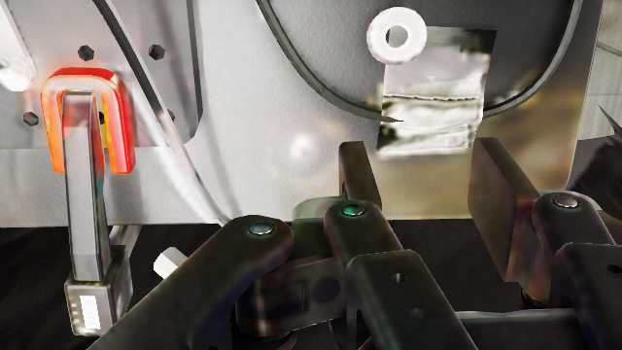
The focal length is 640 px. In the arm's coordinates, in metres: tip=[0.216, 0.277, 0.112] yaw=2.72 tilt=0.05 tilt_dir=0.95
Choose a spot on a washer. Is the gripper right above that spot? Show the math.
Washer: pixel (375, 38)
Spot straight below the gripper: (382, 69)
Offset right in the picture ≈ -0.003 m
Offset up in the picture ≈ 0.014 m
Picture right, in the arm's axes = (cos(yaw), sin(yaw)) = (cos(2.72), sin(2.72)) = (-0.912, 0.409)
Picture up, in the arm's axes = (-sin(yaw), cos(yaw)) = (-0.409, -0.912)
Move = offset right × picture right + offset up × picture up = -0.003 × (-0.912, 0.409) + 0.014 × (-0.409, -0.912) = (-0.003, -0.014) m
New position = tip + move = (0.216, 0.277) + (-0.003, -0.014) = (0.213, 0.263) m
Length of the move = √((-0.003)² + (-0.014)²) = 0.014 m
Lined up (within 0.02 m)? 0.014 < 0.02, so yes
